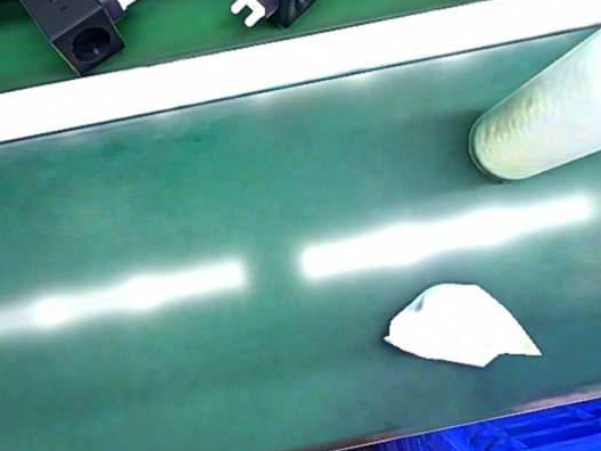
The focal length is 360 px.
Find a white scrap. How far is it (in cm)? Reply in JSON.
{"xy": [430, 330], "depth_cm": 30.0}
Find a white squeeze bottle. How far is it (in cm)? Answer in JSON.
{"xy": [507, 146], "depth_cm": 30.9}
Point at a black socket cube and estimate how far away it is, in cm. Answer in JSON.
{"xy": [56, 0], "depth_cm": 31.6}
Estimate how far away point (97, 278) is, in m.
0.353
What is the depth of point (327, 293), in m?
0.350
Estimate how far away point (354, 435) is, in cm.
33.7
